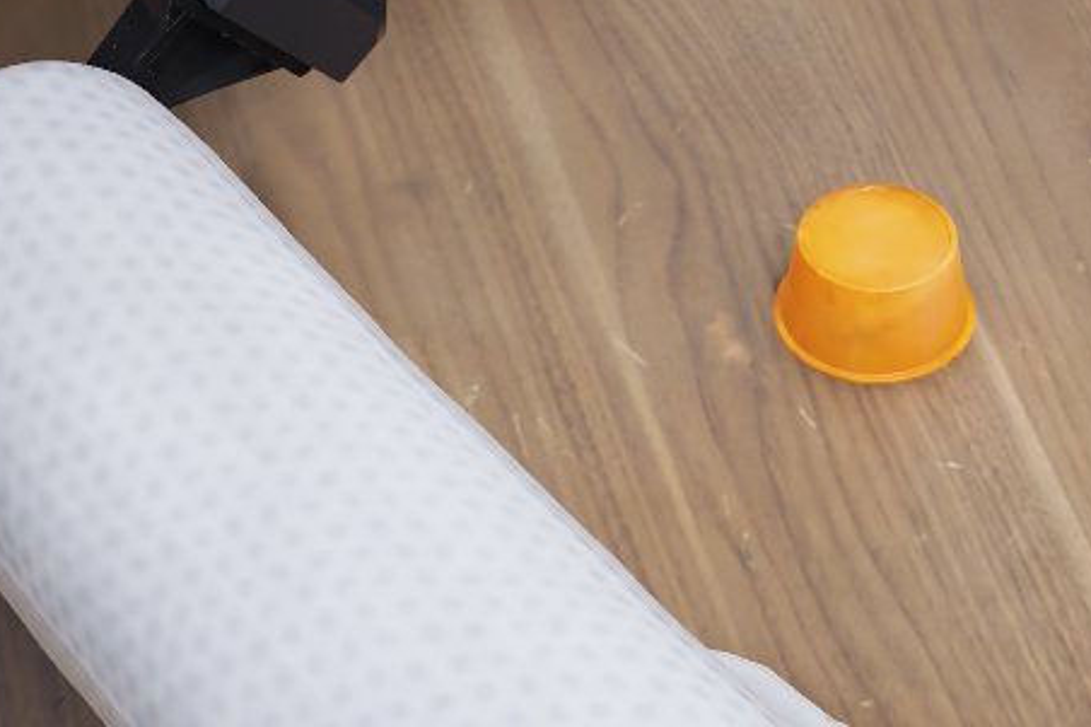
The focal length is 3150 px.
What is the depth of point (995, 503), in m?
0.914
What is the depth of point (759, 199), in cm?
101.0
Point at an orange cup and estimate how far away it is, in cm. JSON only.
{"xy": [867, 291], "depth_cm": 93.1}
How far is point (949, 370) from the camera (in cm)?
95.3
